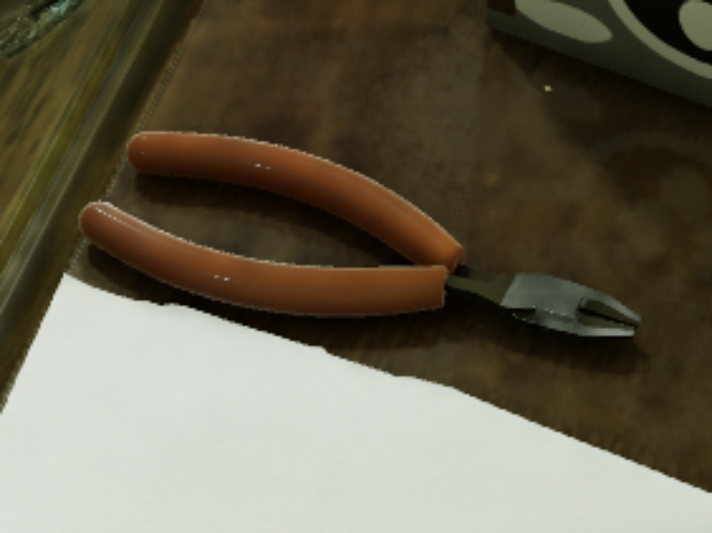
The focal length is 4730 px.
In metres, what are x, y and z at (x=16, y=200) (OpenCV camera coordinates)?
(-0.077, -0.015, 1.075)

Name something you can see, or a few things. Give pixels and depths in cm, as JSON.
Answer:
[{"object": "pliers", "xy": [137, 248], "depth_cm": 104.4}]

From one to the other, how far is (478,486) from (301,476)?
1.47 inches

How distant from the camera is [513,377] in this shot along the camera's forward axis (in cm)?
103.0

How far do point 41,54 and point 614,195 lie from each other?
0.156 metres

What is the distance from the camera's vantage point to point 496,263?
1.059 metres

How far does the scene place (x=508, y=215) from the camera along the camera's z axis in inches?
42.23

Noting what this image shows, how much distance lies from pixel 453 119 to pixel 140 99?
0.242 ft

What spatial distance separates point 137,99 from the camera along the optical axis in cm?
110.8

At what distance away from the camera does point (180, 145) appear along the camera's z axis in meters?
1.070

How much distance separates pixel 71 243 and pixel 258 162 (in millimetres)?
46

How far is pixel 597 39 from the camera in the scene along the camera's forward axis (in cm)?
111.0

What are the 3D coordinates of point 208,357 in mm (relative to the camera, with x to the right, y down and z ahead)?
(-32, 20, 1027)

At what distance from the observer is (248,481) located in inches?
39.25

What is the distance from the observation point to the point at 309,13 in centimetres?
112.8
